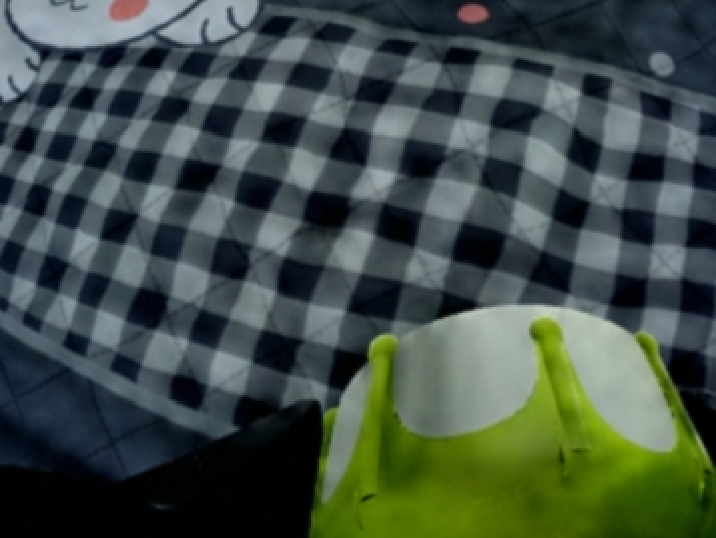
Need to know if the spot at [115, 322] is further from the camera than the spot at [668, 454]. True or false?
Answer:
true
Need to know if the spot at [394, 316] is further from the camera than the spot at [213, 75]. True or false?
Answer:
false
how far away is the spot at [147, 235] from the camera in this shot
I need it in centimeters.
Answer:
15.1 centimeters
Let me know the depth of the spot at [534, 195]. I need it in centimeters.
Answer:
13.6 centimeters
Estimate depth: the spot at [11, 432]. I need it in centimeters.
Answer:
14.3 centimeters
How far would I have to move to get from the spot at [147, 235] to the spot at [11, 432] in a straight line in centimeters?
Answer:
7.6 centimeters
